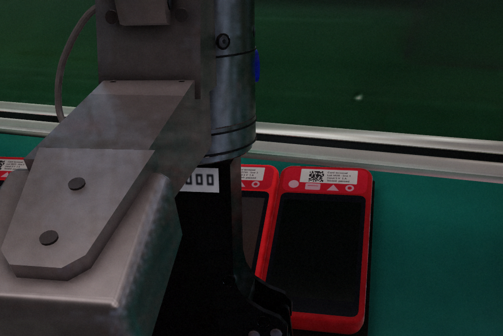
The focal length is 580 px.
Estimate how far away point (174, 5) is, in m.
0.188
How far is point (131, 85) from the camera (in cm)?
19.2
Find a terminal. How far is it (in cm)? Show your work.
Pixel: (316, 201)
Endpoints: (267, 246), (368, 252)
Span in pixels = sqrt((368 - 267)^2 + (252 - 246)^2) = 101 px
Real span ≈ 6.2 cm
Depth = focal length * real span / span in pixels = 580 * 6.2 / 101 = 35.6 cm
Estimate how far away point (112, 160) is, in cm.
14.5
